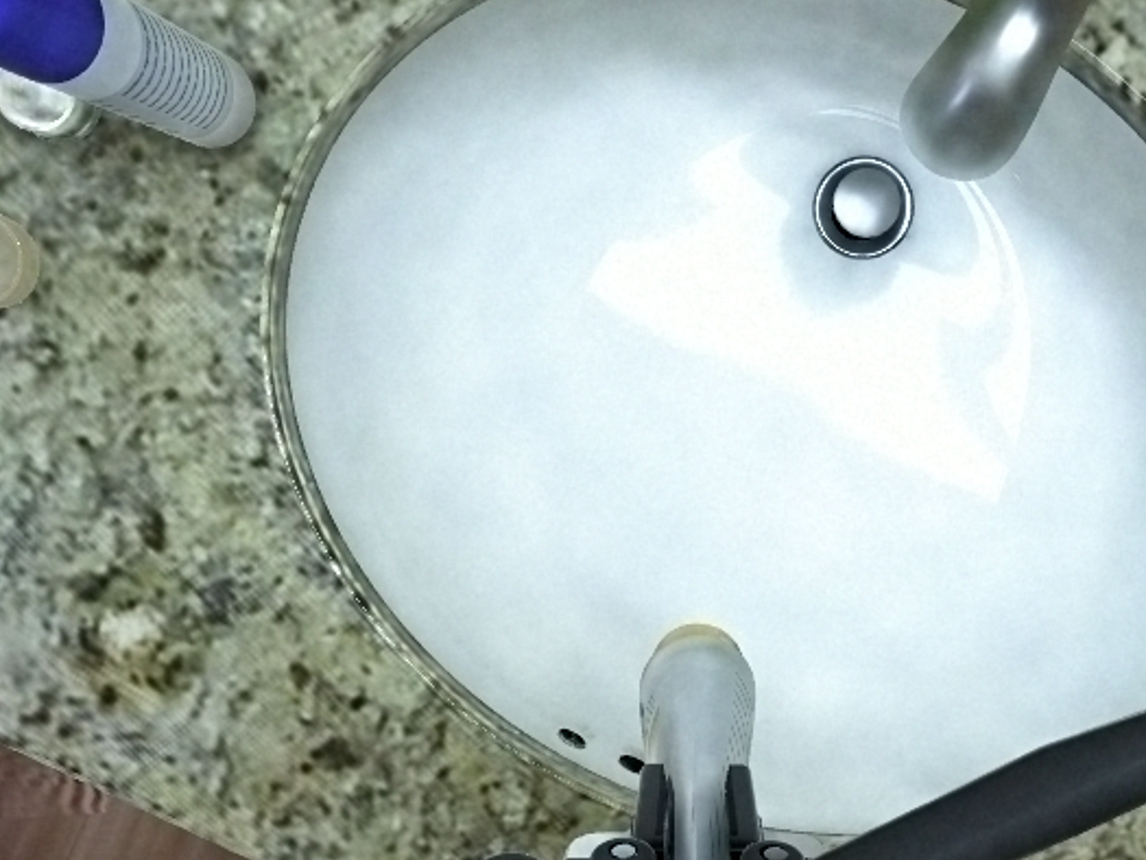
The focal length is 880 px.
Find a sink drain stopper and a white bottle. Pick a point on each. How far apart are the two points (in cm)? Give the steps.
Sink drain stopper: at (863, 208), depth ≈ 48.3 cm
White bottle: at (166, 86), depth ≈ 28.4 cm
Offset across the image ≈ 26.3 cm
Depth offset = 48.3 − 28.4 = 19.9 cm
Straight-line distance = √(offset across the image² + depth offset²) = √(26.3² + 19.9²) = 33.0 cm
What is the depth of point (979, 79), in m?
0.26
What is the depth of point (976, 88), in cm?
26.2
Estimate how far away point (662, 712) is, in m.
0.22
